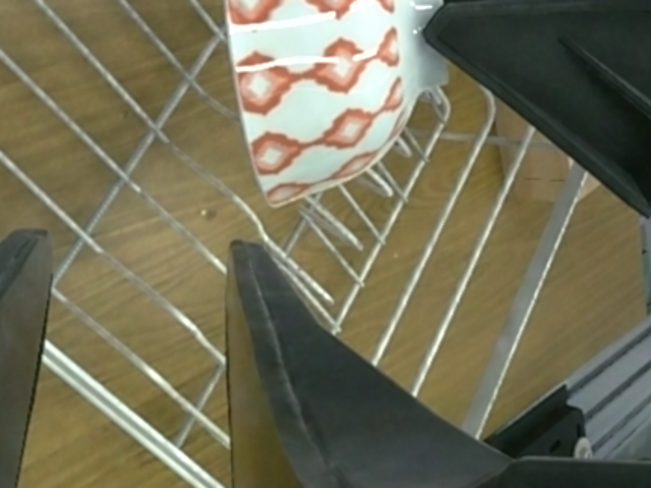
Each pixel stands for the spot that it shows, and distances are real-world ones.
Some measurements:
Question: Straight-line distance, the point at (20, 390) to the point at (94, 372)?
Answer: Around 34.6cm, point to point.

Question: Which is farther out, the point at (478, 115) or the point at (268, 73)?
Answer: The point at (478, 115) is the farther one.

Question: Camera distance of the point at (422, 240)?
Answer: 65.2cm.

